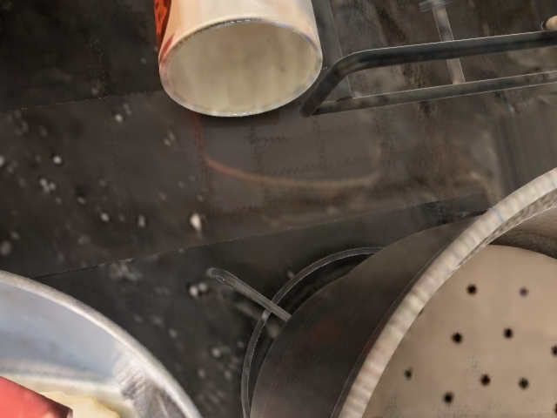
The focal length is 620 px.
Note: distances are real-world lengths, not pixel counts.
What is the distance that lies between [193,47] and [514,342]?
0.254m

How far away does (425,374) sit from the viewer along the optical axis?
16.4cm

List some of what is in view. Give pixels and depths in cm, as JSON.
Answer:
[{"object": "grate", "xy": [269, 305], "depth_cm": 29.7}, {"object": "wire dish rack", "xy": [341, 93], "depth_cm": 19.6}]

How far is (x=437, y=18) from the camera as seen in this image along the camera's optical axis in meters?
0.216

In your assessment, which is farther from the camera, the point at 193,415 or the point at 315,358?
the point at 193,415

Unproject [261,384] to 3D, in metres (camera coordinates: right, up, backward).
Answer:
(-0.006, -0.057, -0.203)

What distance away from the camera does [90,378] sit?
269 mm

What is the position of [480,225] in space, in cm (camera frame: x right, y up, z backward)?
(3.0, -0.2, -9.1)

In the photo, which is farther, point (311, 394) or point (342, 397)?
point (311, 394)

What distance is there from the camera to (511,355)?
0.170 metres

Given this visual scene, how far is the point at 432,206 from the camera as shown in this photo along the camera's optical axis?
376 mm

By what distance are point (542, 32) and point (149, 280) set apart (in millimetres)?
230

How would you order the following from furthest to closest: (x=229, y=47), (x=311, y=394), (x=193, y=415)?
(x=229, y=47) > (x=193, y=415) > (x=311, y=394)

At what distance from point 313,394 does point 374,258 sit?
4.7cm

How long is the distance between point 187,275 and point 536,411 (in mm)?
209

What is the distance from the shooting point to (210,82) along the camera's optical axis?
353 mm

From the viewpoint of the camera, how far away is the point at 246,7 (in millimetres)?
281

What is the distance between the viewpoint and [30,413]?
0.819 ft
